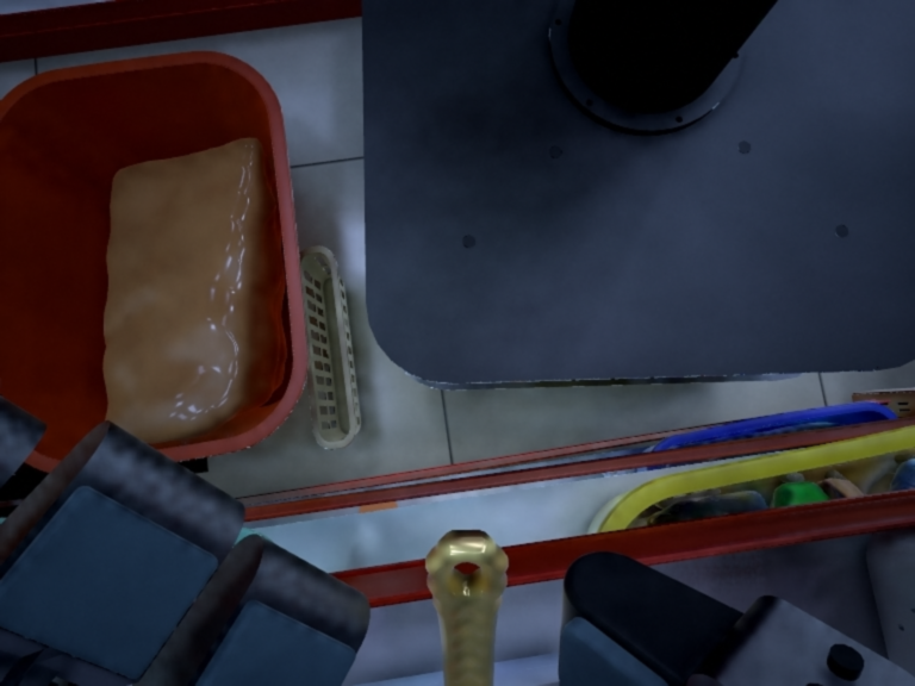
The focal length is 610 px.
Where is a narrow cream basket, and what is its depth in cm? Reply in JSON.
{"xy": [346, 376], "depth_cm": 83.7}
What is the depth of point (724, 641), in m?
0.082
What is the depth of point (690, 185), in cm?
59.4
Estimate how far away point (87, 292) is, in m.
0.894
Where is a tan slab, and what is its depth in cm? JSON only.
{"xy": [197, 209], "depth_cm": 82.7}
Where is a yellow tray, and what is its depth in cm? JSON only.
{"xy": [620, 518], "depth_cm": 38.7}
